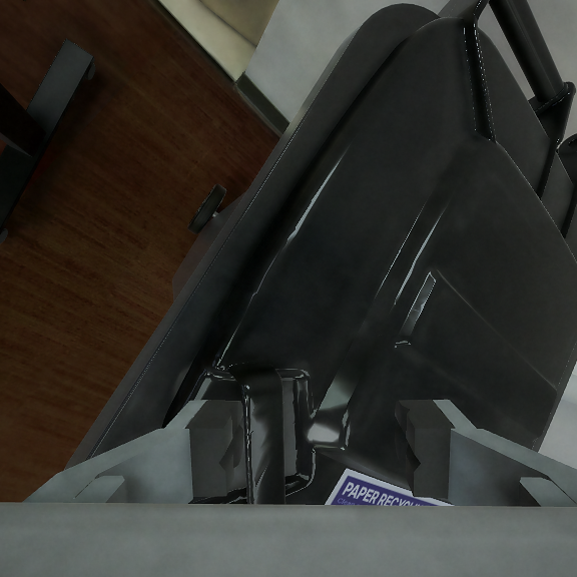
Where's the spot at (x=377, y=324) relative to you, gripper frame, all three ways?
right: 3.9cm; up: 0.6cm; forward: 10.6cm

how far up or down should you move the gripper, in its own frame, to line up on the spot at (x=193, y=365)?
down: 1.6cm

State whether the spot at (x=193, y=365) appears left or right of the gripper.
left

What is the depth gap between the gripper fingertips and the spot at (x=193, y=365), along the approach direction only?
approx. 8.7cm

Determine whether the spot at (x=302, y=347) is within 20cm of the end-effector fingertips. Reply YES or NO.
YES

